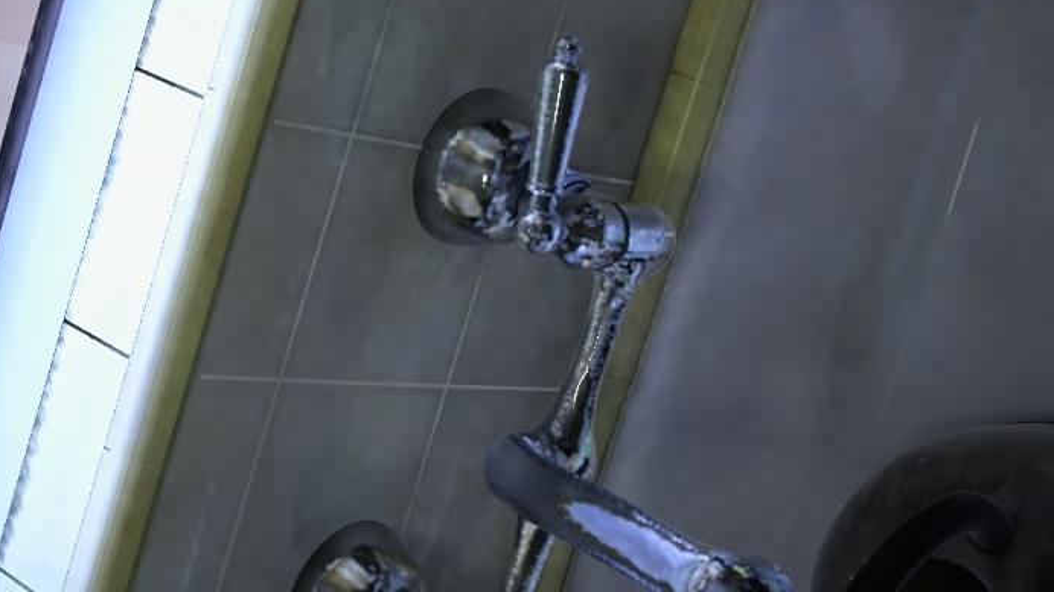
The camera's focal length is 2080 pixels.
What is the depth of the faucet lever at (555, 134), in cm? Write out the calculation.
Physical size ≈ 8.7 cm
Edges: (535, 253), (572, 35)
Apparent size = √((572 − 535)² + (253 − 35)²) = 221 px
Depth = focal length × physical size ÷ apparent size = 2080 × 8.7 ÷ 221 = 81.9 cm
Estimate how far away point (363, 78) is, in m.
0.86
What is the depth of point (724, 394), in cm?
106.7
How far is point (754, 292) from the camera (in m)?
1.06
